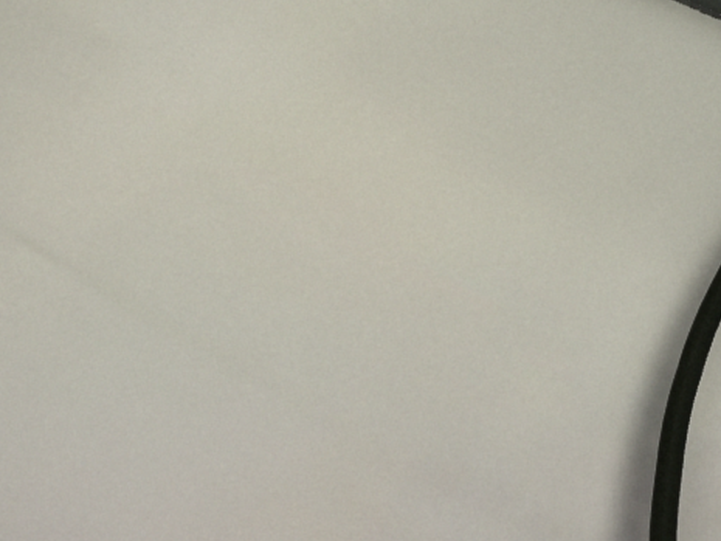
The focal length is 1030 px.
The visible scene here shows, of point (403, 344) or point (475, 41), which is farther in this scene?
point (475, 41)

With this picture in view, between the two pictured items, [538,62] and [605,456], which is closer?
[605,456]

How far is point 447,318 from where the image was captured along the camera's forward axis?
18.8cm

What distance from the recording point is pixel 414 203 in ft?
0.654

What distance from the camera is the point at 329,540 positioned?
0.168 meters

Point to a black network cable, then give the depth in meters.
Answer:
(667, 518), 0.152 meters

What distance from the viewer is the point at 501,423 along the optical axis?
0.179 meters

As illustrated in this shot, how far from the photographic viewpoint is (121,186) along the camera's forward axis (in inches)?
7.85

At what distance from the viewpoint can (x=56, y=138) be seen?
0.670 feet

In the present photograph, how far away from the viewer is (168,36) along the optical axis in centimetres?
21.7

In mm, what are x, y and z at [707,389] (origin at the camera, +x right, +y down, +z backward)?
(61, 21, -183)

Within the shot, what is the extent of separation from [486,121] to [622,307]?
0.155ft

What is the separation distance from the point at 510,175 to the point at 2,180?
9.9cm

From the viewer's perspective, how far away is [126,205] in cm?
19.7

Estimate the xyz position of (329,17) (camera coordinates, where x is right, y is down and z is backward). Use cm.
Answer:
(-0.7, -5.4, -22.1)

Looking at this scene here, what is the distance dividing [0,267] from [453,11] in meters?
0.108

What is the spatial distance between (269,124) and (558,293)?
6.6 cm
